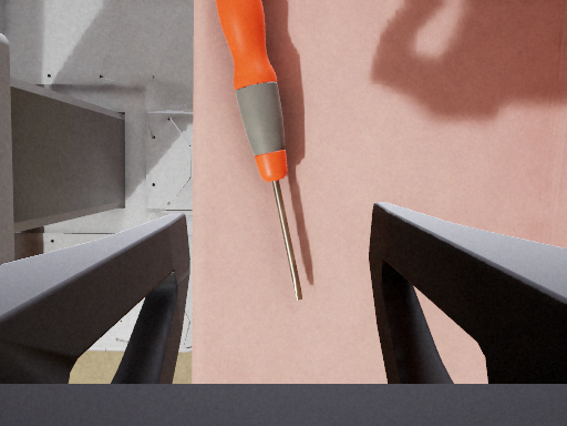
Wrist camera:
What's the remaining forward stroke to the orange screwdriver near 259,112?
66 millimeters
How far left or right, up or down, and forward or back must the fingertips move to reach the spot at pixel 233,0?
15 millimeters to the left, 38 millimeters up, 79 millimeters forward
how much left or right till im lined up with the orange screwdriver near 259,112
7 millimeters to the left
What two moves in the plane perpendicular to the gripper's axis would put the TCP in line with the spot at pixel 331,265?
18 millimeters to the right, 47 millimeters down
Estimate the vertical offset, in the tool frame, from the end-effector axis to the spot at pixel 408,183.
21 millimeters down
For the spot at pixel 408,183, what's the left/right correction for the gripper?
45 millimeters to the right
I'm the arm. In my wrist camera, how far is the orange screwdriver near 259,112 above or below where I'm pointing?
6 millimeters up
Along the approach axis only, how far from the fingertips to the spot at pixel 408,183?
70 millimeters
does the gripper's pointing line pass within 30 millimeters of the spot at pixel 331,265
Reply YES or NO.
NO
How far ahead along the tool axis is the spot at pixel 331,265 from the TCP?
58 millimeters
